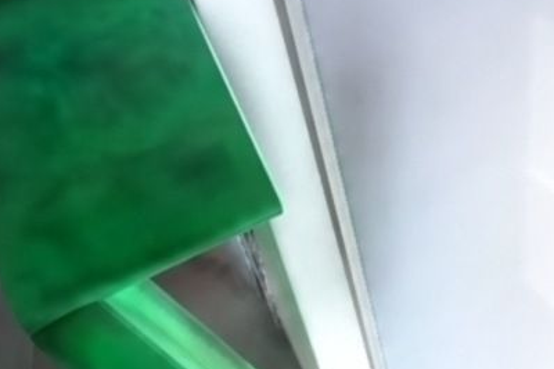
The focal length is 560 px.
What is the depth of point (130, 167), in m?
0.13
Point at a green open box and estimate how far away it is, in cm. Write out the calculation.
Location: (25, 53)
Endpoints: (14, 310), (276, 189)
Apparent size = √((276 − 14)² + (310 − 189)²) = 289 px
Actual size ≈ 6.2 cm
Depth = focal length × actual size / apparent size = 560 × 6.2 / 289 = 12.0 cm
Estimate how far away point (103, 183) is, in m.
0.12
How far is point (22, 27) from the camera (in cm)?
12.3
